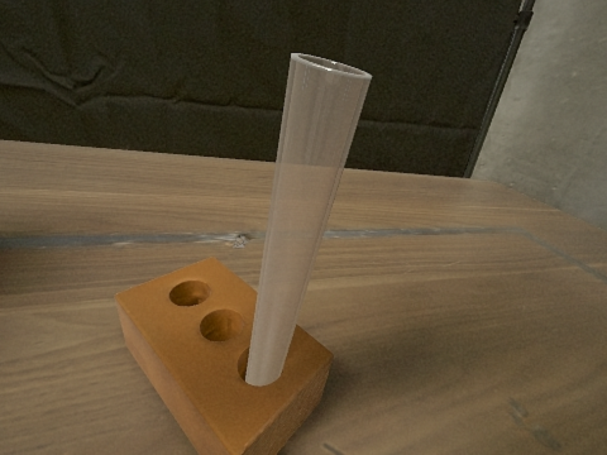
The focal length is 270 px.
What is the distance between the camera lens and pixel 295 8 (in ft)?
1.40

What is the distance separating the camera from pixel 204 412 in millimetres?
100

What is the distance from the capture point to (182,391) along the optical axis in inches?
4.23

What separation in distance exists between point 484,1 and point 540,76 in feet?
0.69

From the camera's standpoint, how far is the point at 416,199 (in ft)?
1.49

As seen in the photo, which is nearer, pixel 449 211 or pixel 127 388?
pixel 127 388

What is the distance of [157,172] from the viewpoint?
0.39 m

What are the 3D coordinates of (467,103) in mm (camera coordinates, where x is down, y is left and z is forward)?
(-283, -375, 594)

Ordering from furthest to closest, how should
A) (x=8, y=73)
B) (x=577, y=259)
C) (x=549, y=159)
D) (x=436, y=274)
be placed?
(x=549, y=159)
(x=8, y=73)
(x=577, y=259)
(x=436, y=274)

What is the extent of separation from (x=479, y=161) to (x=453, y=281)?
60.6 centimetres

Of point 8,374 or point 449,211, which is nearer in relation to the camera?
point 8,374

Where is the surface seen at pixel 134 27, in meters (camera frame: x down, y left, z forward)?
(-0.271, 0.225, 0.389)

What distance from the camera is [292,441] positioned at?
128 millimetres

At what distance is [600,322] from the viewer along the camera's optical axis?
0.23 metres

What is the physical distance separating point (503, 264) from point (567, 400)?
16.6 cm

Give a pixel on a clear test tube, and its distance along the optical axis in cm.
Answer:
(314, 156), 5.2 cm

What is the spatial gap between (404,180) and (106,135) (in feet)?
1.70

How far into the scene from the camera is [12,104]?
1.298ft
